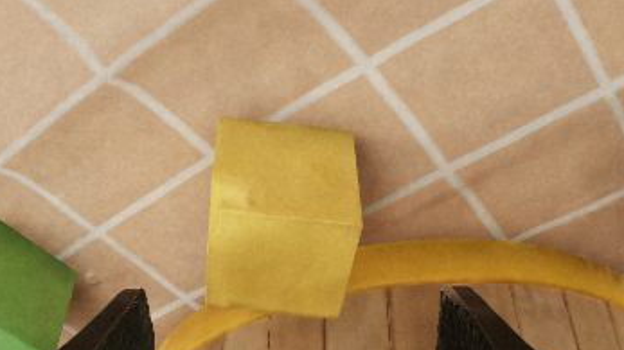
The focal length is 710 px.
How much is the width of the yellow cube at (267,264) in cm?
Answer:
3.5 centimeters
